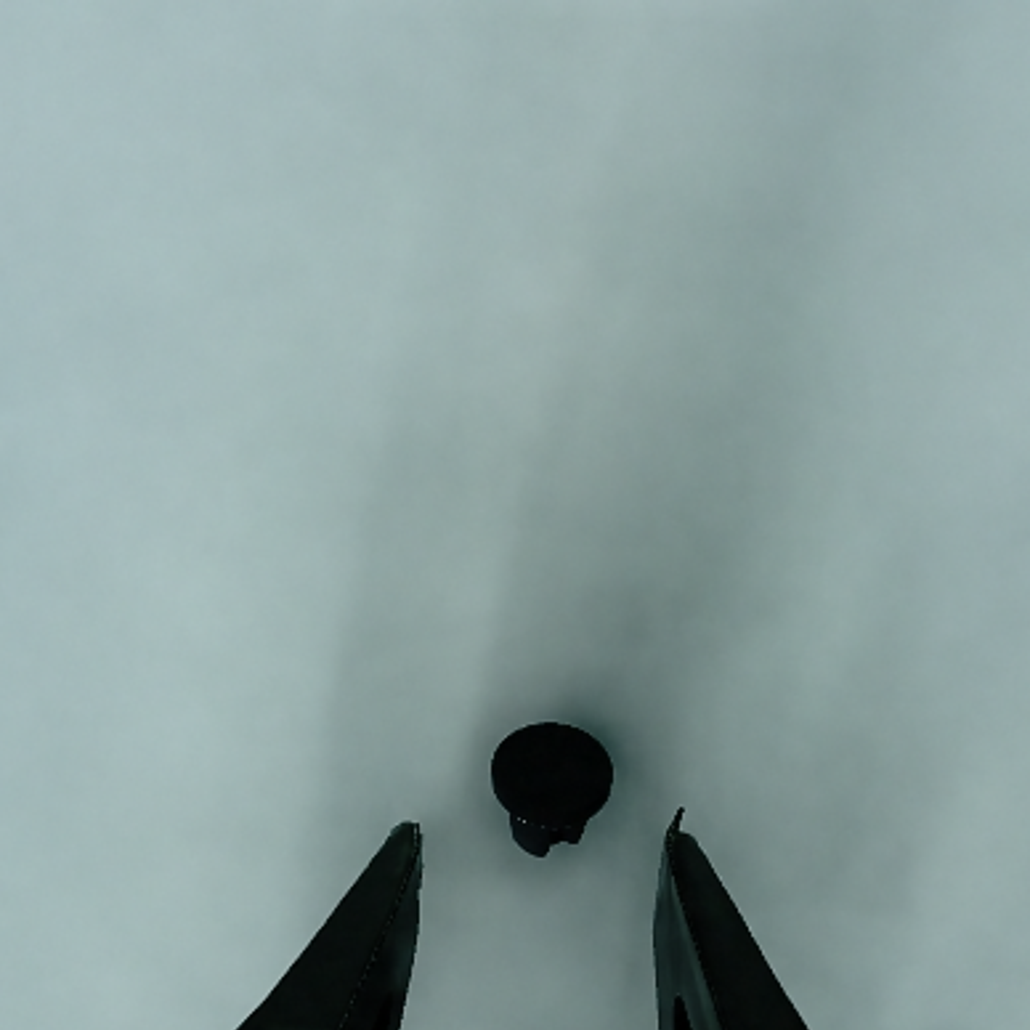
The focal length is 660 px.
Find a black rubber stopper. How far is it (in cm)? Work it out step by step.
Position in the image: (556, 795)
Edge pixels: (531, 725), (578, 840)
Apparent size = √((578 - 531)² + (840 - 725)²) = 124 px
Real size ≈ 1.9 cm
Distance = focal length · real size / apparent size = 660 · 1.9 / 124 = 10.1 cm
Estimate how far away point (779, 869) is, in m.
0.115
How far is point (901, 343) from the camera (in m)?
0.106
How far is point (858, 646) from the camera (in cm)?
11.1
